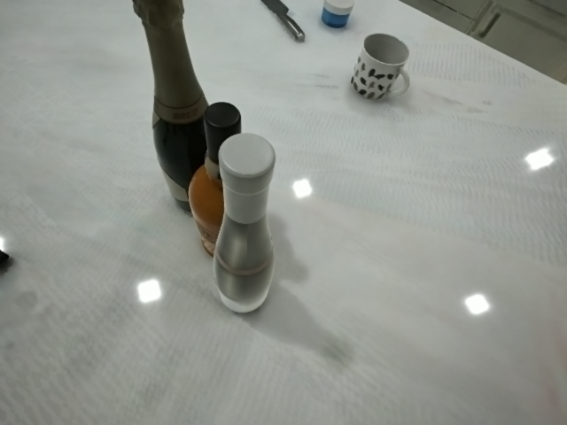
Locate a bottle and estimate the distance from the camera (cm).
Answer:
[246, 204], 19.6 cm

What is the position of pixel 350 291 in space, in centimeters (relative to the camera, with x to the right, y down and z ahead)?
(9.9, 11.7, 46.0)

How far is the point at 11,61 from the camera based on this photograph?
23.18 inches

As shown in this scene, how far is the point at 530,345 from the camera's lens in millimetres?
455

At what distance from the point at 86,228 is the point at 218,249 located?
289 mm

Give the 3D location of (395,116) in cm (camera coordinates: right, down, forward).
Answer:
(23.3, -20.0, 64.6)

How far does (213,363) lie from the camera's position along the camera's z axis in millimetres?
394

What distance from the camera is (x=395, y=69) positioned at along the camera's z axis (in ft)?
1.95

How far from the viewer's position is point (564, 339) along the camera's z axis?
0.47 metres

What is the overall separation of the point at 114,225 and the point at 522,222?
27.01 inches

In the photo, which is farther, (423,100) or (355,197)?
(423,100)

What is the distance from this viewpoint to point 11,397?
0.35 meters

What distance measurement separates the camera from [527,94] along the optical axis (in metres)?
0.74

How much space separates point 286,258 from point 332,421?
216 millimetres

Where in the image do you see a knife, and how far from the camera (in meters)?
[291, 24], 0.723 meters

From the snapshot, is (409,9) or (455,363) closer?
(455,363)

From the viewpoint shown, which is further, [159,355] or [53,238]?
[53,238]

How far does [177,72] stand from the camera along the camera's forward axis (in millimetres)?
288

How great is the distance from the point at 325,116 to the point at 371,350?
1.410ft

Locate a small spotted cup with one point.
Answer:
(376,73)
